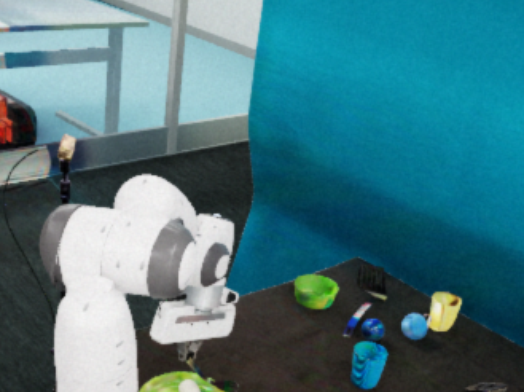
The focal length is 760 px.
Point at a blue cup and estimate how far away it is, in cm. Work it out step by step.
Pixel: (371, 360)
Opposite edges: (366, 388), (371, 342)
Span in pixels = sqrt((371 - 366)**2 + (388 - 342)**2) = 46 px
True span ~ 10.0 cm
Depth = focal length * true span / span in pixels = 760 * 10.0 / 46 = 165.2 cm
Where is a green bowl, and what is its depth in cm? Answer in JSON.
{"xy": [312, 290], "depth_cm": 205.9}
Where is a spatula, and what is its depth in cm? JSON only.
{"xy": [370, 290], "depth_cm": 210.8}
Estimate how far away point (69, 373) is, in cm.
100.4
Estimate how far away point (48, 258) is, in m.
1.028
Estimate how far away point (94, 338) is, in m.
0.975
